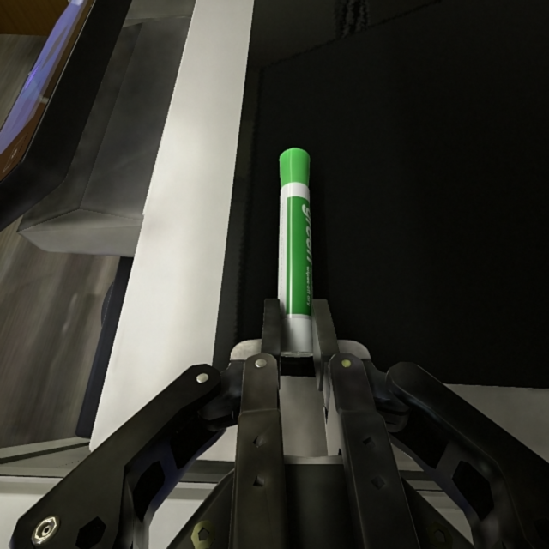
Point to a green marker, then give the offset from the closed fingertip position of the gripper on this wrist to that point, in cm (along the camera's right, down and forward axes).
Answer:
(301, 335), offset (0.2, 0.7, -1.3)

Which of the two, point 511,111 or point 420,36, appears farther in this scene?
point 420,36

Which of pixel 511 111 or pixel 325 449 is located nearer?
pixel 325 449

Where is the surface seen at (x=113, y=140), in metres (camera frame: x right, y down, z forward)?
(-0.132, -0.110, 0.252)

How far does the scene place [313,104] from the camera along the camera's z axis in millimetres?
227

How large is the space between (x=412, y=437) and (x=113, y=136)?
0.945 ft

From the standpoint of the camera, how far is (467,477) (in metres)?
0.09

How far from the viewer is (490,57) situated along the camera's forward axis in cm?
24.9

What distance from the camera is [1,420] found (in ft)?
3.43

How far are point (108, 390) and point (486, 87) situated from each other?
32.6 cm

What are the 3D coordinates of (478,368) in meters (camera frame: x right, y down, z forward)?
(0.102, 0.047, 0.155)

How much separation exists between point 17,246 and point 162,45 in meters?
1.41

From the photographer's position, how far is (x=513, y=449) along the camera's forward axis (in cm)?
7.9

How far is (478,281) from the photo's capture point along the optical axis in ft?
0.57

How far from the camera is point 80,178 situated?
24.2 cm

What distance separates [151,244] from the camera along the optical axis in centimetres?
18.2

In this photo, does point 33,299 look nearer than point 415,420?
No

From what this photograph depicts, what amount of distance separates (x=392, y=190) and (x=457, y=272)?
6.4cm
